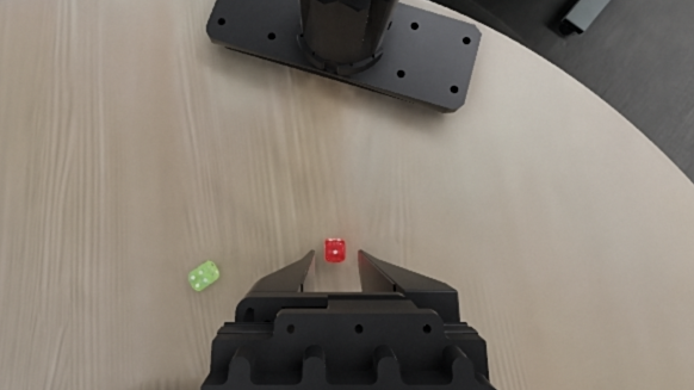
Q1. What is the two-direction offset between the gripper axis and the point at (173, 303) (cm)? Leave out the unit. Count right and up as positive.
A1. -11.6, -3.3

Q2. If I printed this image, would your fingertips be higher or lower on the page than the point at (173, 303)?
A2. higher

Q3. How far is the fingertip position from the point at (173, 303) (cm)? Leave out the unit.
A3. 12.1

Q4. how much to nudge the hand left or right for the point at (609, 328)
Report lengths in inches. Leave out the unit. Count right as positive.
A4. 7.6

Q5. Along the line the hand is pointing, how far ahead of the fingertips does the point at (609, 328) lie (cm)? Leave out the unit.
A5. 1.3

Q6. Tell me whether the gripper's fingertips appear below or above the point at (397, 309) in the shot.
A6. above

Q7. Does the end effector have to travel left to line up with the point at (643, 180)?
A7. no

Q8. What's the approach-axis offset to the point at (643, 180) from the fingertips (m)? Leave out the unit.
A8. 0.011

